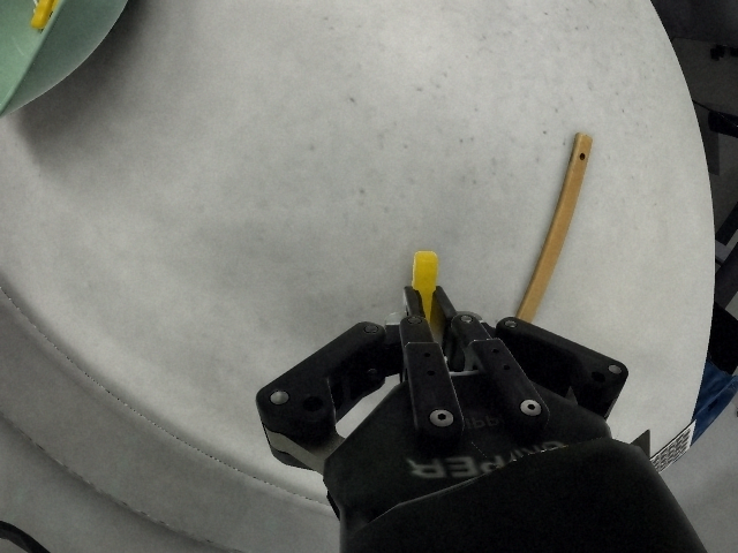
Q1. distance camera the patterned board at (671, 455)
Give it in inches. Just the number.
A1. 21.8

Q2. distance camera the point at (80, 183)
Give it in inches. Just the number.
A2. 5.9

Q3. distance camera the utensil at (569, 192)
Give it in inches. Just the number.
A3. 6.8

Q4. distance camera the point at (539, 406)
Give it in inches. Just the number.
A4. 2.8

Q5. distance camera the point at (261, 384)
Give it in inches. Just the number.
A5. 9.5

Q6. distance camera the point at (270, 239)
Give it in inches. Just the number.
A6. 7.2

